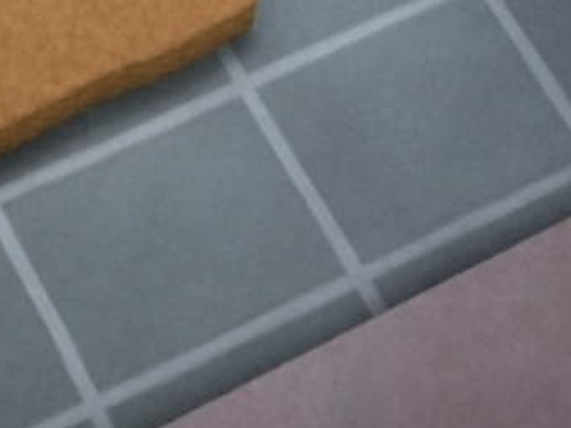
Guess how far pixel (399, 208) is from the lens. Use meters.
about 0.280 meters
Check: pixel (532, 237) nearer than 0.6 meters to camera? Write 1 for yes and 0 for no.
1
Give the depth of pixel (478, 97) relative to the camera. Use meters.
about 0.290 meters
